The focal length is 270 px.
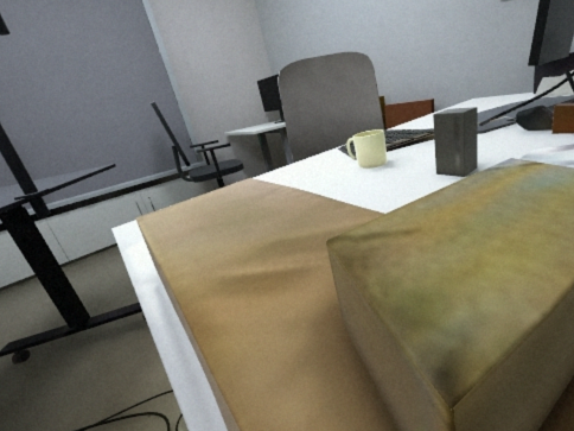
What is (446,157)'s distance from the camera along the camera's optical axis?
44.5 centimetres

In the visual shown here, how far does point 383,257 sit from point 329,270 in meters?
0.086

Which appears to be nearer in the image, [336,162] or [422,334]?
[422,334]

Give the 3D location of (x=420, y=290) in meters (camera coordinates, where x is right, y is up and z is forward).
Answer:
(0.043, -0.022, 0.078)

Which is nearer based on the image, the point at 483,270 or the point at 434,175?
the point at 483,270

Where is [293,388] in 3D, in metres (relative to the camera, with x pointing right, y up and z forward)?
(0.007, -0.068, 0.121)

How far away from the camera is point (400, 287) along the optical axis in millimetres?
82

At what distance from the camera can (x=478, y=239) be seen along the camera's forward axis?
0.296ft

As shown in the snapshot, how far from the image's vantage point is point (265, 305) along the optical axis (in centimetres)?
17.2

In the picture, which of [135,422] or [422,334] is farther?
[135,422]

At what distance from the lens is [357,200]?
0.469 meters

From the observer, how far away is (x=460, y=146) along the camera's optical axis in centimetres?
41.4

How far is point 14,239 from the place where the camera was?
143.9cm

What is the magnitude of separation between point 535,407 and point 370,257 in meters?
0.063

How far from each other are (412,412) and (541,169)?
5.94 inches

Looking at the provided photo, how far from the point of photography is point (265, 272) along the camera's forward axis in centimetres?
20.3

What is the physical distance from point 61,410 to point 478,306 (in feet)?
5.412
